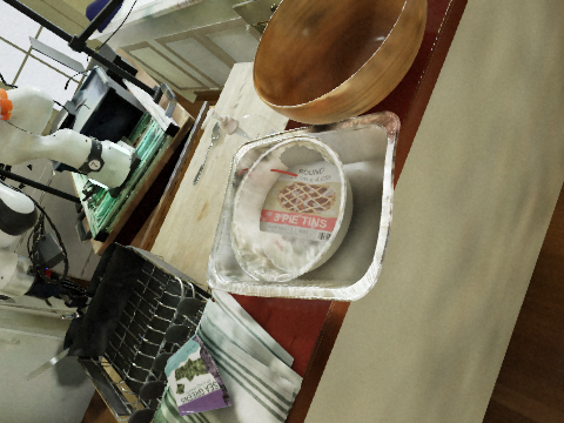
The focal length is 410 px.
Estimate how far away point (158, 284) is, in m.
1.08
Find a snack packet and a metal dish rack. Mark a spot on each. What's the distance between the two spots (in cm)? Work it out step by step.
Snack packet: pixel (186, 381), depth ~ 63.5 cm
Metal dish rack: pixel (115, 405), depth ~ 91.5 cm
Offset in the image plane ~ 27.8 cm
Depth offset = 91.5 - 63.5 = 28.0 cm
Straight-line distance = sqrt(offset in the image plane**2 + depth offset**2) = sqrt(27.8**2 + 28.0**2) = 39.5 cm
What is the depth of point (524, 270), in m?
1.30
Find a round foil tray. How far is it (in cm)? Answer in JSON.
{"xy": [299, 175], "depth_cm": 67.2}
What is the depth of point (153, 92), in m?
1.61
